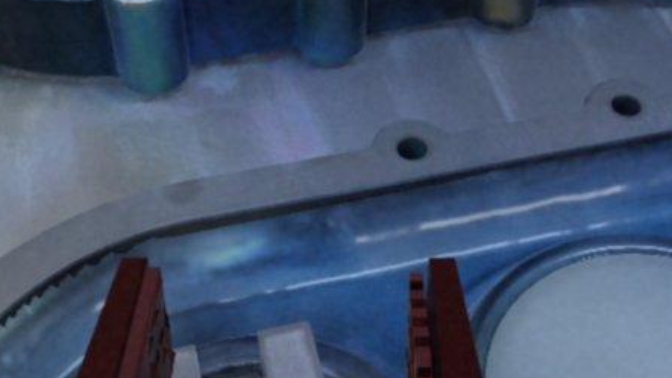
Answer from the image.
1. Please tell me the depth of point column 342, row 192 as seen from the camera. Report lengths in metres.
0.312
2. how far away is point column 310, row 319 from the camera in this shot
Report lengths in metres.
0.312
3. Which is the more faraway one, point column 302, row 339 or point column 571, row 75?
point column 571, row 75
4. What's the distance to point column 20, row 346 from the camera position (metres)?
0.293
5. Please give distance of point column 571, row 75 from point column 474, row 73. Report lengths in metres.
0.038
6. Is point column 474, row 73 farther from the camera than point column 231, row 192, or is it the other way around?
point column 474, row 73
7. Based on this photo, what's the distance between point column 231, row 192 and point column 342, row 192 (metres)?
0.033
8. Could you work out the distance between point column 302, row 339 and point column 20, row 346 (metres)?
0.084
